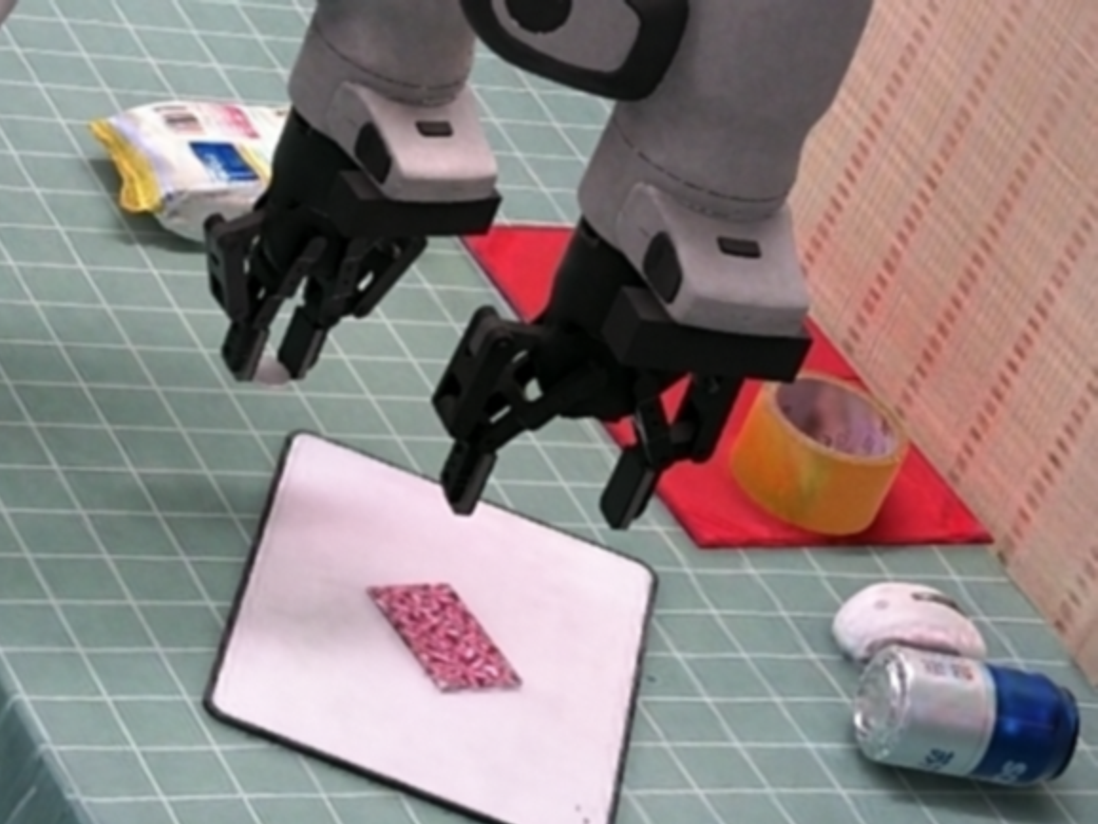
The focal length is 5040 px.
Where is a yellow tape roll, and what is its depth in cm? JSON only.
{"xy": [791, 441], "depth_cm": 295.3}
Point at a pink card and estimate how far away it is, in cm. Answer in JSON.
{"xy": [449, 627], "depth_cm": 275.3}
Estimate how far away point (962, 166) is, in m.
3.101
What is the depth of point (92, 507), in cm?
273.6
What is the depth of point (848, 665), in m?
2.880
